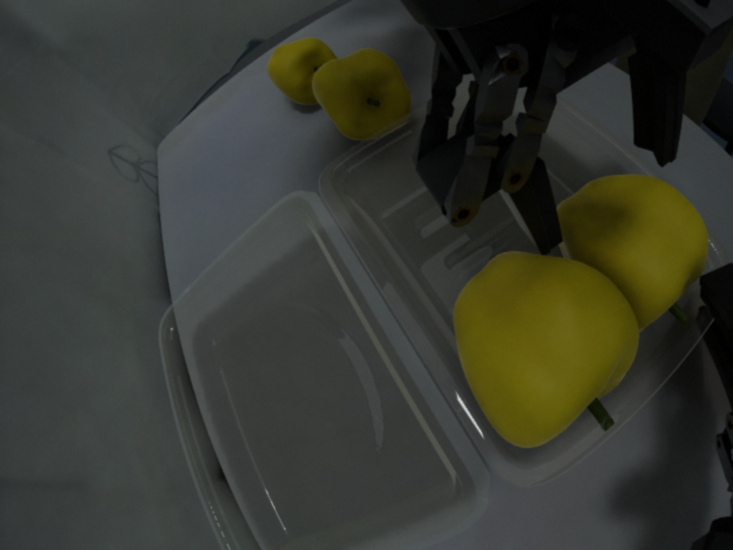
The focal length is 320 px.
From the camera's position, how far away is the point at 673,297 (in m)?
0.087

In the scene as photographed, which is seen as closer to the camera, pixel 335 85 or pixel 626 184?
pixel 626 184

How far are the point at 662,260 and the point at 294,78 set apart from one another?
31.6 cm

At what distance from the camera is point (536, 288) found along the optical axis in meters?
0.106

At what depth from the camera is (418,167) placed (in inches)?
4.29

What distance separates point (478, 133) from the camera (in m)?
0.075

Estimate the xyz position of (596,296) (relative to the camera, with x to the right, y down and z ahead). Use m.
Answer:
(0.082, 0.008, 0.095)

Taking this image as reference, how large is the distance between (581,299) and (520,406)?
0.140 ft

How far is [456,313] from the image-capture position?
13.9 centimetres

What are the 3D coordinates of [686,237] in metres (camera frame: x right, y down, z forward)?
(0.133, -0.016, 0.086)

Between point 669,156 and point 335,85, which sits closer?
point 669,156

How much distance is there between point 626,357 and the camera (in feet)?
0.303

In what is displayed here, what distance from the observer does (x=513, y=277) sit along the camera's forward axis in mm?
122

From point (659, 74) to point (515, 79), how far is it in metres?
0.083

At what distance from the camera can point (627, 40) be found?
57 millimetres

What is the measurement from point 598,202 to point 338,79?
186 mm

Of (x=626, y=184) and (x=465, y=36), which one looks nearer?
(x=465, y=36)
